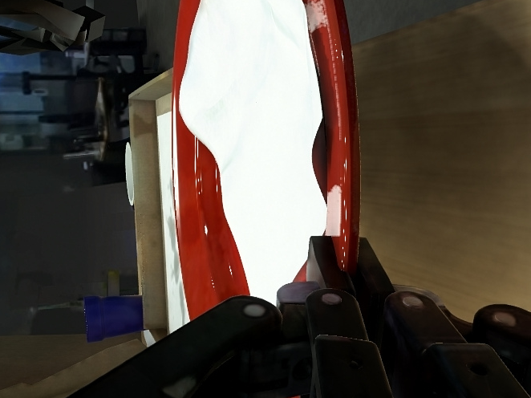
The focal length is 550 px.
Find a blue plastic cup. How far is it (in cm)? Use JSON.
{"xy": [101, 316], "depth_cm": 101.8}
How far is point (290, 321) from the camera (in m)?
0.13
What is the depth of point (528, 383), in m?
0.11
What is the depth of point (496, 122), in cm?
22.9
